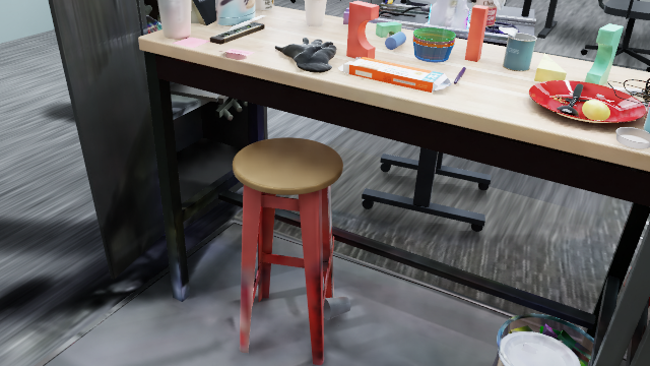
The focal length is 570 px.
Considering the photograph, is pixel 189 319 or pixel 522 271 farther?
pixel 522 271

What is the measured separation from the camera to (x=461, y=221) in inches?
103.50

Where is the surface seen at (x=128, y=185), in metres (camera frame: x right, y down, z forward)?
(-0.752, 0.010, 2.196)

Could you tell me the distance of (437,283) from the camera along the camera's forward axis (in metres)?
2.35

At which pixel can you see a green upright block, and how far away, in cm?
(603,57), 149.0 cm

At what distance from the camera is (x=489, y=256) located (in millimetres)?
2519

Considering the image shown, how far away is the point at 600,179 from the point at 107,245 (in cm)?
169.3

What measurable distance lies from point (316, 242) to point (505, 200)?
1527 mm

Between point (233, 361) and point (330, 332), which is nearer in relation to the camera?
point (233, 361)

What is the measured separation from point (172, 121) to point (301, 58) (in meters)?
0.57

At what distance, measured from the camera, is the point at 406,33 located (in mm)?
1882

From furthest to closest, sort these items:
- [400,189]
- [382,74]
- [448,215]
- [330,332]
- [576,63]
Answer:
[400,189]
[448,215]
[330,332]
[576,63]
[382,74]

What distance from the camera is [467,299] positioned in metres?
2.26

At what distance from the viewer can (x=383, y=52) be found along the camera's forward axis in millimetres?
1688

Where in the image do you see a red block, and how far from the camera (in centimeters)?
(361, 42), 159.8 centimeters

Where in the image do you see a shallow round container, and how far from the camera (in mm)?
(640,142), 1173 mm

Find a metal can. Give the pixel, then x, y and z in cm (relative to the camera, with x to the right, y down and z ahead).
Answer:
[520,63], at (53.7, -32.8, 157.6)

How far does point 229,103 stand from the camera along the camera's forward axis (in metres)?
2.82

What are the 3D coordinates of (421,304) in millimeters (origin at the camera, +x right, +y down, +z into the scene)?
(379, 474, 2239)

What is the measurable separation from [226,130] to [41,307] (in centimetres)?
135.8

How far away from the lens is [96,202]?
2.05 metres
